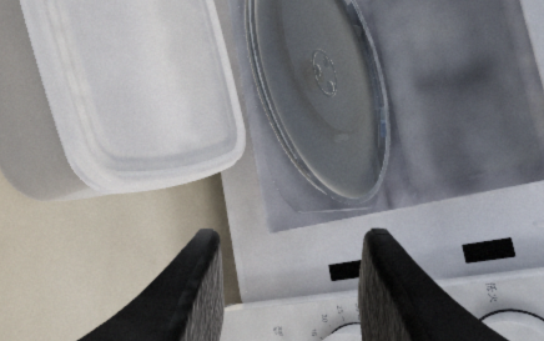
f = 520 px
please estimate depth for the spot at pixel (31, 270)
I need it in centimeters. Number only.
24.8
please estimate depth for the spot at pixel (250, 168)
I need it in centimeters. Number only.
34.7
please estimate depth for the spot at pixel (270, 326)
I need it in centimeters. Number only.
29.9
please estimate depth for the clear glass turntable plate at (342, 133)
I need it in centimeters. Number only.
47.7
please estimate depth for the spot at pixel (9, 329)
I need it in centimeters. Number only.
23.3
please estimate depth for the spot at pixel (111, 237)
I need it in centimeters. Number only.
29.4
